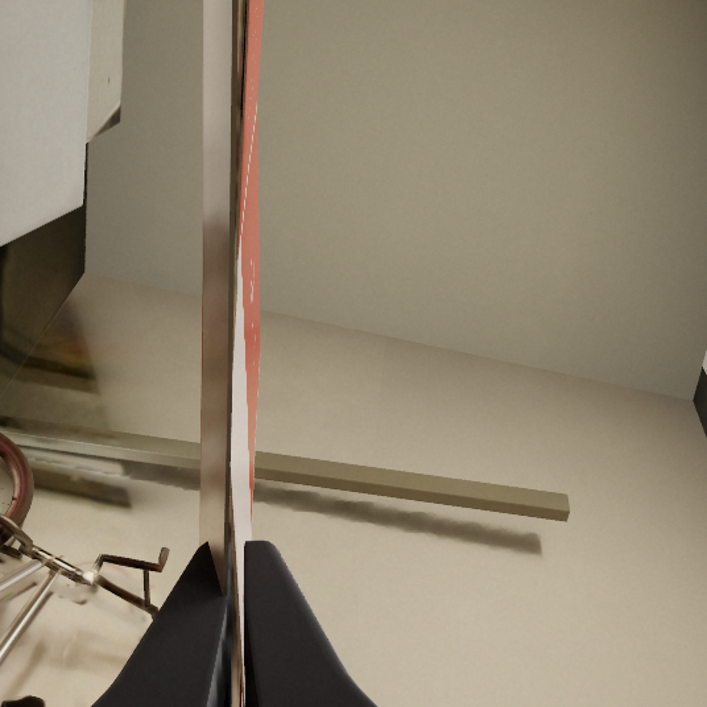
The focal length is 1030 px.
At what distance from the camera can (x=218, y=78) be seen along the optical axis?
0.258 feet

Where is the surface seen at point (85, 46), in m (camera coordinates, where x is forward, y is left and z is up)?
(0.515, 0.135, 0.154)

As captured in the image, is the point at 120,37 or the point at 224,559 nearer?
the point at 224,559

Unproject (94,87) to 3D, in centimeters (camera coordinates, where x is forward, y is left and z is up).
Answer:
(77.2, 19.5, 20.0)

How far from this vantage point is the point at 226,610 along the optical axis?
0.306 feet

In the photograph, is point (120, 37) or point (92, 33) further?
point (120, 37)

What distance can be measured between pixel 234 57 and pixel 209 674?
0.05m

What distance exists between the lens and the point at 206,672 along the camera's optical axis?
0.08 metres

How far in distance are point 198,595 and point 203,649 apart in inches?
0.46

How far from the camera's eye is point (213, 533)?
0.10 meters

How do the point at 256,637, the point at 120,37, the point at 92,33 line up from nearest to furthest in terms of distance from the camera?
the point at 256,637 < the point at 92,33 < the point at 120,37

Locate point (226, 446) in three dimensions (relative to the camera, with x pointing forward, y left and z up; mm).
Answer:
(86, 11, -8)

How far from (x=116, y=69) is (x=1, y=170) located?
0.39 m

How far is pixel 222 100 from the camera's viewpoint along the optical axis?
0.08 meters

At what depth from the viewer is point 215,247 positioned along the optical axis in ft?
0.29

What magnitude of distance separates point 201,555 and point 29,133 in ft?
1.39

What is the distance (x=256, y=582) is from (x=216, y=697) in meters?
0.01

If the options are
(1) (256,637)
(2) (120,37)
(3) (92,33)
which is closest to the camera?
(1) (256,637)

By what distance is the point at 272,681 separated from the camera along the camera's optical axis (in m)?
0.08

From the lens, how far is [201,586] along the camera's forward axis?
0.10 metres

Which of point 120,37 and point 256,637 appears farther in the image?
point 120,37

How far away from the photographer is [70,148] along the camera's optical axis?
0.53 m
